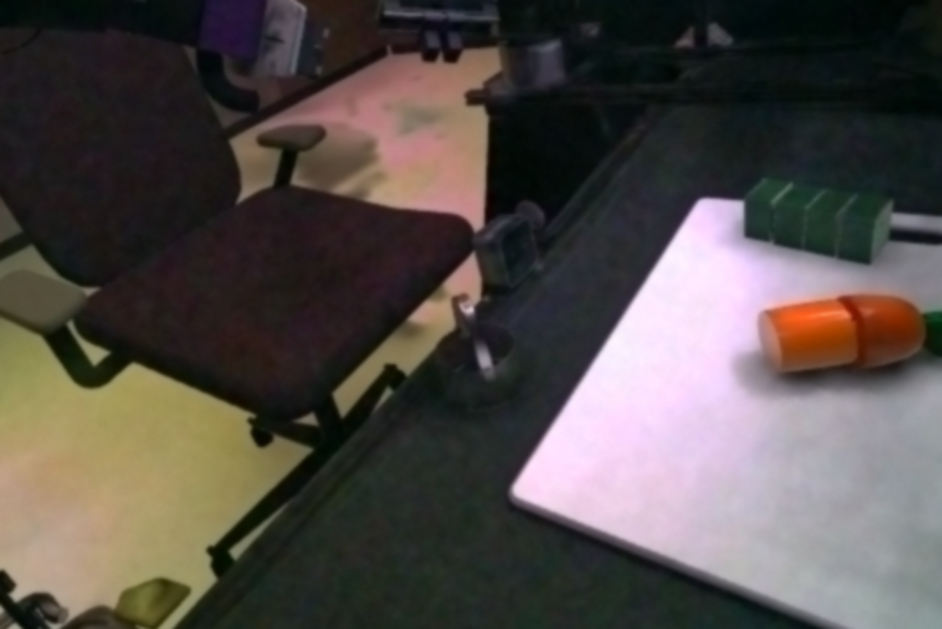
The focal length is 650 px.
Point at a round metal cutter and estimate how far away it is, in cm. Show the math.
Pixel: (490, 379)
Endpoints: (464, 293), (486, 410)
Size in the image = sqrt((486 - 464)^2 + (410 - 293)^2) = 119 px
True size ≈ 8.0 cm
Distance from the camera = focal length * true size / size in the image = 650 * 8.0 / 119 = 43.7 cm
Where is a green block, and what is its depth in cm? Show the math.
Pixel: (788, 213)
Endpoints: (781, 246), (805, 185)
Size in the image = sqrt((805 - 781)^2 + (246 - 185)^2) = 66 px
True size ≈ 4.9 cm
Distance from the camera = focal length * true size / size in the image = 650 * 4.9 / 66 = 48.3 cm
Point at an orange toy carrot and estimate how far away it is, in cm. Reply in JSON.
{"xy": [885, 332], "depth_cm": 35.4}
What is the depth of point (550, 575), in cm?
32.1
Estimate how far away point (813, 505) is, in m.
0.314
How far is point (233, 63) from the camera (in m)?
0.467
